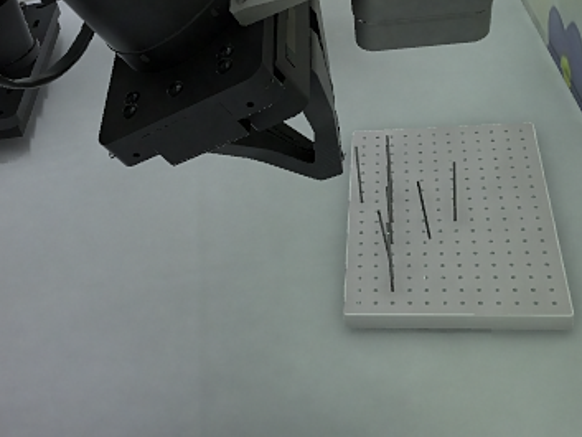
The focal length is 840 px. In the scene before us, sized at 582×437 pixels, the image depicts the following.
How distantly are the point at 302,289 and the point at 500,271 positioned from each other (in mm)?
119

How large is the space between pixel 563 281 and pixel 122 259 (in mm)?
281

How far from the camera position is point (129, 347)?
0.52 meters

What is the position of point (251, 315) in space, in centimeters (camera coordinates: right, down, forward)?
(-2.5, 6.0, 52.1)

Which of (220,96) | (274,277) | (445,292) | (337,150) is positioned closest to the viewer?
(220,96)

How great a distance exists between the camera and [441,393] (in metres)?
0.46

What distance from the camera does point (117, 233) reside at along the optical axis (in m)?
0.59

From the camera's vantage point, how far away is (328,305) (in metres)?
0.52

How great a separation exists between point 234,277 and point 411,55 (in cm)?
27.7

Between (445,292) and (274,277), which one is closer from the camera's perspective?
(445,292)

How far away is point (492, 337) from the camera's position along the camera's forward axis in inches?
19.17

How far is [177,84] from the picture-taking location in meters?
0.26

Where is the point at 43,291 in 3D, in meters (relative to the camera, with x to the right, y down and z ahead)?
(-0.169, 0.050, 0.561)

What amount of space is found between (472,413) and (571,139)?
240mm

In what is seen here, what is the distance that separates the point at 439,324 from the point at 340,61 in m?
0.30

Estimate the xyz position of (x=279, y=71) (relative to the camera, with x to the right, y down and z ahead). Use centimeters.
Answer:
(-0.4, -4.5, 25.3)

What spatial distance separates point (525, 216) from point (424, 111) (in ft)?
0.48

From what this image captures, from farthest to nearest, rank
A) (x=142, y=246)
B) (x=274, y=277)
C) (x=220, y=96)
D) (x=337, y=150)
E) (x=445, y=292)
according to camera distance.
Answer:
(x=142, y=246) > (x=274, y=277) > (x=445, y=292) > (x=337, y=150) > (x=220, y=96)

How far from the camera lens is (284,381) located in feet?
1.58

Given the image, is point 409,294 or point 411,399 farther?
point 409,294

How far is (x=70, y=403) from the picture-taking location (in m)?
0.49

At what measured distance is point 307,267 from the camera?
54.5 cm

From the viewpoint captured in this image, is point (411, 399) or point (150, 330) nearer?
point (411, 399)
